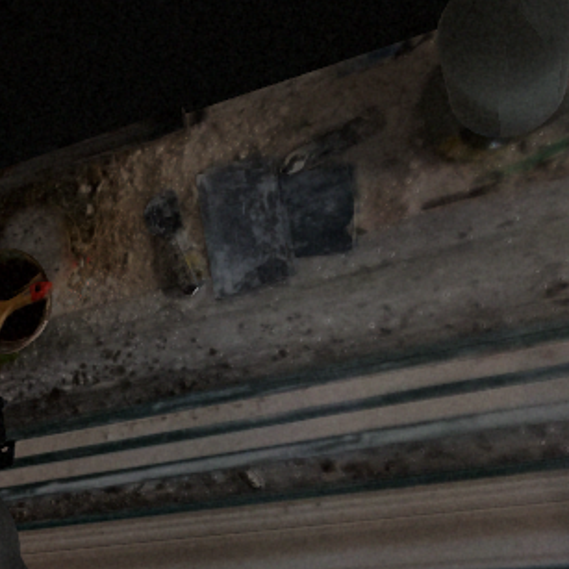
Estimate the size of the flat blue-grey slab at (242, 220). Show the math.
Actual size ≈ 20.3 cm
Opposite edges: (235, 170), (253, 287)
Apparent size = √((253 - 235)² + (287 - 170)²) = 118 px
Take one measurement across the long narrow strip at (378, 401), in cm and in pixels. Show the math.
Actual size ≈ 12.5 cm
Opposite edges: (371, 363), (387, 446)
Apparent size = √((387 - 371)² + (446 - 363)²) = 85 px
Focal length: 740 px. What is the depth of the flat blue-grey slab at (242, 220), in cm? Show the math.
Distance = focal length · actual size / apparent size = 740 · 20.3 / 118 = 127.3 cm
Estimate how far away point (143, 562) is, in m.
1.240
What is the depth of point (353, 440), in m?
1.124
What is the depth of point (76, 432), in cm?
132.2
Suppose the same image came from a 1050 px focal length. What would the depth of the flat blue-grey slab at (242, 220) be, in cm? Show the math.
Distance = focal length · actual size / apparent size = 1050 · 20.3 / 118 = 180.6 cm
